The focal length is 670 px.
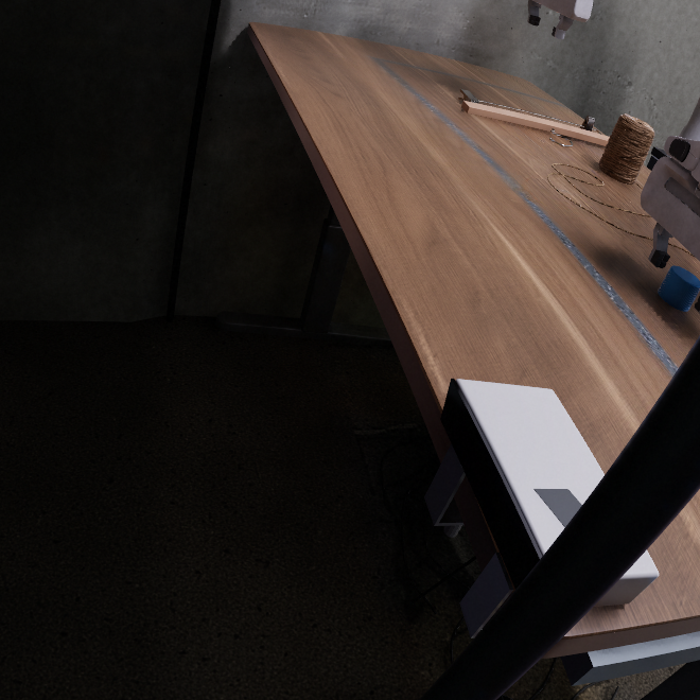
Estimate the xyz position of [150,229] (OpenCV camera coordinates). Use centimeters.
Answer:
(-51.0, -32.2, 166.1)

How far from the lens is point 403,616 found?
126.7 cm

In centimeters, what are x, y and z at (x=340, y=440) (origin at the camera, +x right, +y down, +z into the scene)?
(-2.2, 22.3, 163.3)

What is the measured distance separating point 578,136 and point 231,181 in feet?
2.88

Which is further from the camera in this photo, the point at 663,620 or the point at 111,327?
the point at 111,327

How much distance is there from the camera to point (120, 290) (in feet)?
5.69

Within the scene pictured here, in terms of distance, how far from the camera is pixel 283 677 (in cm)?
109.5

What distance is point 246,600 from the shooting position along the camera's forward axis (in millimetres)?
1205

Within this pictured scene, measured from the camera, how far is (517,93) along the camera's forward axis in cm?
141.1

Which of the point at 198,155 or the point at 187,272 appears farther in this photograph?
the point at 187,272

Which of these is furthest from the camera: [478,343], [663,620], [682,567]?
[478,343]

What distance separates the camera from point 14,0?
1194 millimetres

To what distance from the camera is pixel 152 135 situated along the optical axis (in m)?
1.50

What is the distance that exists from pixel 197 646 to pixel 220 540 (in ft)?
0.83

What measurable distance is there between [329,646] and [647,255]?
88.5 centimetres

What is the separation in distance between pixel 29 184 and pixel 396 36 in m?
0.96

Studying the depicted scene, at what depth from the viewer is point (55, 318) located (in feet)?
5.68
